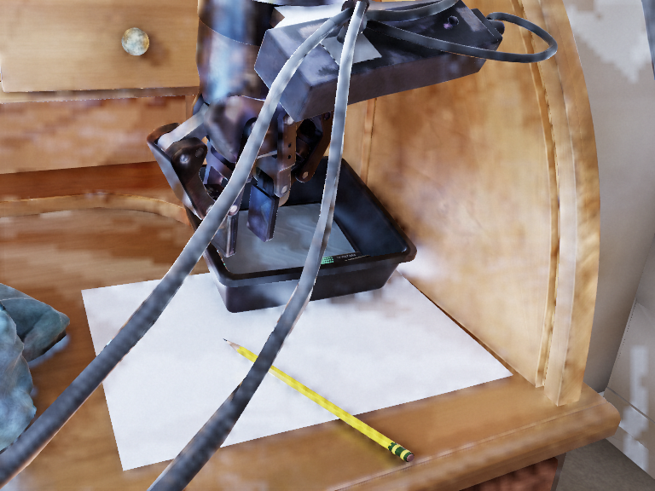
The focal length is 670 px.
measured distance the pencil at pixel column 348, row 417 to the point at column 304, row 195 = 0.306 meters
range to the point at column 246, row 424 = 0.427 meters
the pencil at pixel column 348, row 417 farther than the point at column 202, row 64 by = 0.067 meters
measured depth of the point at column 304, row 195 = 0.690 meters
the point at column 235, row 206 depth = 0.422 meters
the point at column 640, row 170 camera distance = 1.333 meters
